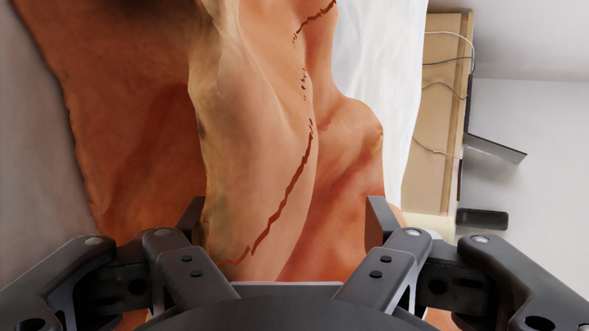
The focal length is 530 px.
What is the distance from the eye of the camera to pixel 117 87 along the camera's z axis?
192mm

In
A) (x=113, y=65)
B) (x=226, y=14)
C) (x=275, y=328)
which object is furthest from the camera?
(x=113, y=65)

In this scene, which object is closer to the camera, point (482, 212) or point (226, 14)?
point (226, 14)

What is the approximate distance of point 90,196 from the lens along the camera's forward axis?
0.196 metres

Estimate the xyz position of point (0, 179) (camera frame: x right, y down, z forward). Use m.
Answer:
(-0.087, 0.004, 0.157)

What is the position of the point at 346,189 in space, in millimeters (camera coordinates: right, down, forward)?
(32, 15, 322)

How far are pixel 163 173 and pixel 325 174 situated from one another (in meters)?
0.104

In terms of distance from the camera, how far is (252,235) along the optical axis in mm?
149

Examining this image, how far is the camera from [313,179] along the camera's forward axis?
196mm

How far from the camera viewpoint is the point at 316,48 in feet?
0.959

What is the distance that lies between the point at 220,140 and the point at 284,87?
0.061 metres

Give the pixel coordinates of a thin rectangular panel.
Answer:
(482, 144)

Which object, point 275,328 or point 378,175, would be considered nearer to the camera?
point 275,328

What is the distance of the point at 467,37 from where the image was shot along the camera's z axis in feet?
6.385

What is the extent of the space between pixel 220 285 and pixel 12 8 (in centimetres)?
11.0

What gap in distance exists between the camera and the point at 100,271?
0.148m

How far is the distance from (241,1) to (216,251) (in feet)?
0.394

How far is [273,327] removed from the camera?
0.216 feet
